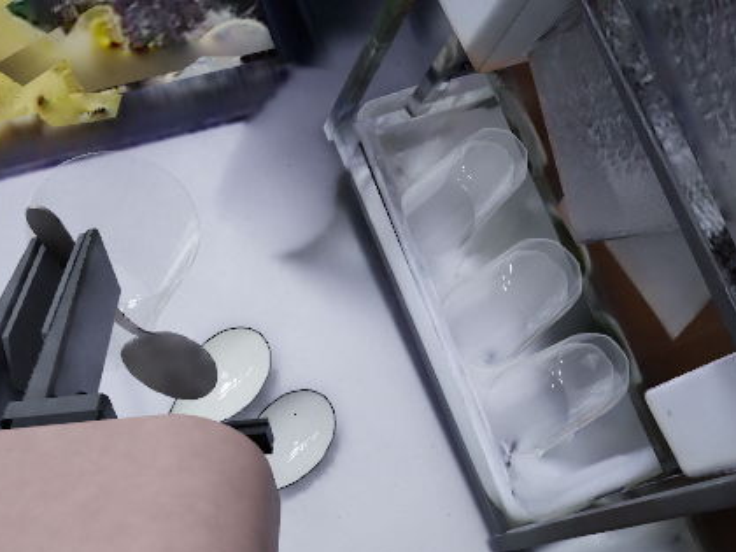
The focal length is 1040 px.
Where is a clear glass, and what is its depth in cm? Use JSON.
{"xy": [542, 388], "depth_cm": 55.5}
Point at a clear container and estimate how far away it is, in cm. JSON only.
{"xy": [509, 323], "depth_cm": 56.9}
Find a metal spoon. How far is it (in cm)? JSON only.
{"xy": [163, 353], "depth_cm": 42.5}
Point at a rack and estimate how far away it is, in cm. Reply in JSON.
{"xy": [726, 400], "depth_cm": 38.9}
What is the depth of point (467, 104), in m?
0.650
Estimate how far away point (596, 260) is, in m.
0.560
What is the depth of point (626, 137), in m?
0.407
